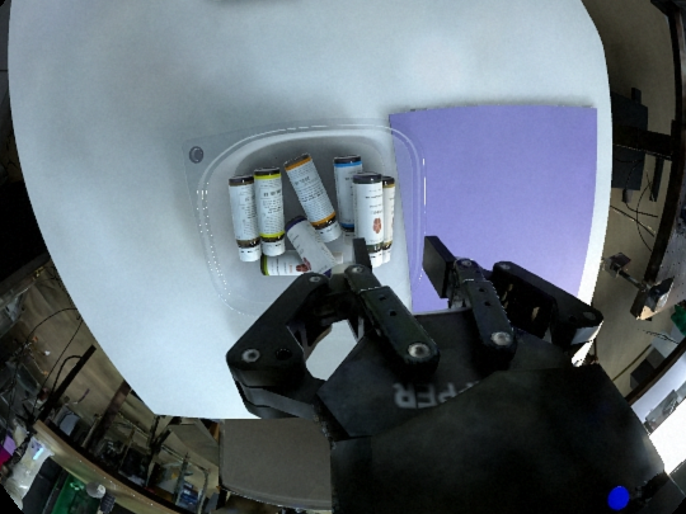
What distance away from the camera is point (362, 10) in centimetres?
18.8

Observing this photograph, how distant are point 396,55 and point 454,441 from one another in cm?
26.7

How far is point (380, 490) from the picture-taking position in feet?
0.115

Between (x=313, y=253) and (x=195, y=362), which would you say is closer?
(x=313, y=253)

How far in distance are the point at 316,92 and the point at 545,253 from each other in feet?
1.018

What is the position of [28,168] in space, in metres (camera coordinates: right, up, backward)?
(-0.450, 0.118, -0.223)

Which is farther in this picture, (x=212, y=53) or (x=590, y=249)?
(x=590, y=249)

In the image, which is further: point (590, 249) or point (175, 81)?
point (590, 249)

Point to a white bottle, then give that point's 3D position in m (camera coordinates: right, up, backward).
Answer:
[243,235], at (-0.089, 0.019, -0.249)

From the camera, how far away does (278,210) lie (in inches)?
9.67

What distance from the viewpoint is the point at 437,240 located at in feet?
0.521

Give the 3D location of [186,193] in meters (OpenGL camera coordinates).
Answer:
(-0.157, 0.062, -0.257)

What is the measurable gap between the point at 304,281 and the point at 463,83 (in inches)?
9.14

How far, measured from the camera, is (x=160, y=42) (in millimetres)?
187

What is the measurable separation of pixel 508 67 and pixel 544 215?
165 millimetres

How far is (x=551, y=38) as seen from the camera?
0.186 m

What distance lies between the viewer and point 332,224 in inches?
9.89

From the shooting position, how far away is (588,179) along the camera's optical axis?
251mm
